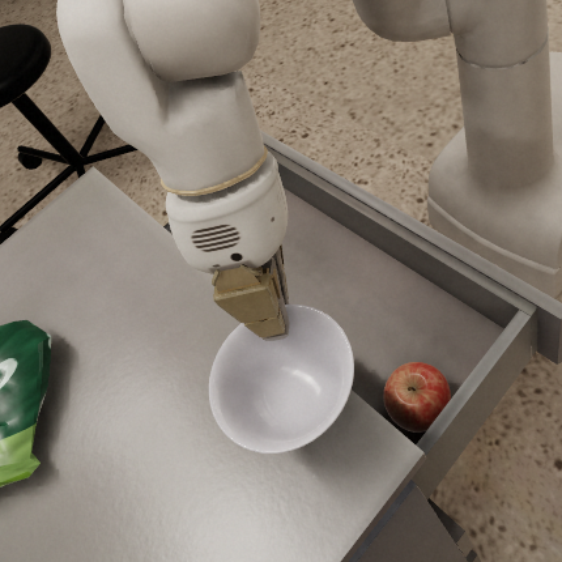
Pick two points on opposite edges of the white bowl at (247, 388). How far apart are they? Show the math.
Actual size ≈ 12.2 cm
Edge pixels: (212, 409), (352, 351)
Size in the image = sqrt((352 - 212)^2 + (409 - 351)^2) = 152 px
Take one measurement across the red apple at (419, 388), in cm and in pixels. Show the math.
Actual size ≈ 7.7 cm
Edge pixels: (394, 421), (435, 368)
Size in the image = sqrt((435 - 394)^2 + (421 - 368)^2) = 67 px
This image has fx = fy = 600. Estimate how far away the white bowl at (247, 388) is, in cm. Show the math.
Depth = focal length * actual size / size in the image = 600 * 12.2 / 152 = 48.2 cm
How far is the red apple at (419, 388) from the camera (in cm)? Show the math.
Depth = focal length * actual size / size in the image = 600 * 7.7 / 67 = 69.0 cm
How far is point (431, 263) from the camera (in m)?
0.796
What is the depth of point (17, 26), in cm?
170.0
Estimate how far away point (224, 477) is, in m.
0.534
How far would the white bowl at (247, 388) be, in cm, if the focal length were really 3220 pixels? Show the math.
Depth = focal length * actual size / size in the image = 3220 * 12.2 / 152 = 258.4 cm
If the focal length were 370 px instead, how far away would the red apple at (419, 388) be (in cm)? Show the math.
Depth = focal length * actual size / size in the image = 370 * 7.7 / 67 = 42.5 cm
